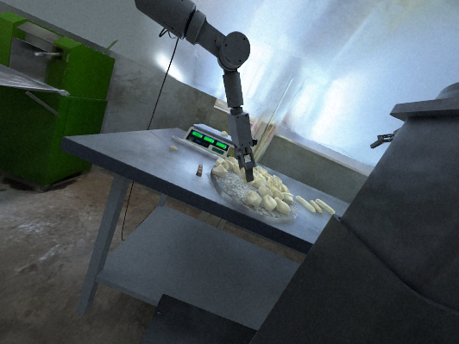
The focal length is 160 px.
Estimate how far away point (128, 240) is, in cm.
89.9
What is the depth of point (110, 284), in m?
0.70
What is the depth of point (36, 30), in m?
1.05
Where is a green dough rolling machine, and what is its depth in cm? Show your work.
Position in the image: (31, 62)
Endpoints: (8, 171), (44, 26)
Size in pixels = sqrt((44 - 8)**2 + (171 - 26)**2) = 149 px
Actual size ~ 107.1 cm
Depth = focal length * actual size / size in pixels = 160 * 107.1 / 149 = 115.0 cm
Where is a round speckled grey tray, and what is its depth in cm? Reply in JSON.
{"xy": [231, 183], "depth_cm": 59.4}
